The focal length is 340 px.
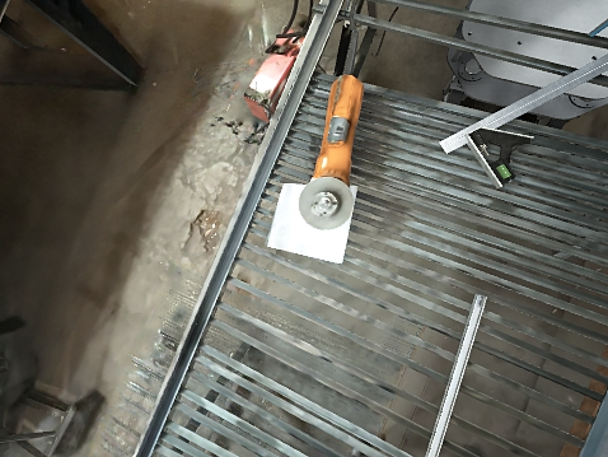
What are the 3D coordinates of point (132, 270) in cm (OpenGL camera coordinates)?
(-88.3, -21.5, -160.1)

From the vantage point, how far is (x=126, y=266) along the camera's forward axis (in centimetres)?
160.5

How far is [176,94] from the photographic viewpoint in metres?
1.676

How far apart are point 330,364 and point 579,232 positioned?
3.550ft

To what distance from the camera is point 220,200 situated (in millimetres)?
1608

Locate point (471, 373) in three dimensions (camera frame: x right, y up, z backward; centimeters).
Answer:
(62.1, -56.8, -147.9)

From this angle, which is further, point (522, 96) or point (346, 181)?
point (522, 96)

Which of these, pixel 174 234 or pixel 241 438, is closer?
pixel 241 438

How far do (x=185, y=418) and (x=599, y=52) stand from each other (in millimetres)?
2001

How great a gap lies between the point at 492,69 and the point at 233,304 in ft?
4.234

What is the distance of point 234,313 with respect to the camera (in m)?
0.680

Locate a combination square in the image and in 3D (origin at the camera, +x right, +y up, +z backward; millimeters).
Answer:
(486, 131), at (308, 171, -678)

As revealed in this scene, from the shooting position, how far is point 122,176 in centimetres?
165.3

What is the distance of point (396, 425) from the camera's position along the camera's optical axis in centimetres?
147.2

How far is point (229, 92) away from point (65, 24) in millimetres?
734

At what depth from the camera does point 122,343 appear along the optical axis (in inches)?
61.74

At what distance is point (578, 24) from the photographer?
3.856ft

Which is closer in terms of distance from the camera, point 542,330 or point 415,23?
point 542,330
